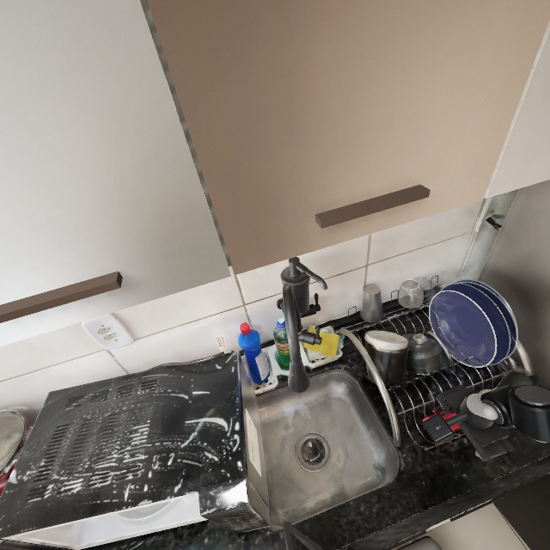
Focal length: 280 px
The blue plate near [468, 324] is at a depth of 81 centimeters.
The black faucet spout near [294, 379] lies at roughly 57 centimeters from the camera.
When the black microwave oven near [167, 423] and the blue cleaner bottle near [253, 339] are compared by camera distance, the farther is the blue cleaner bottle.
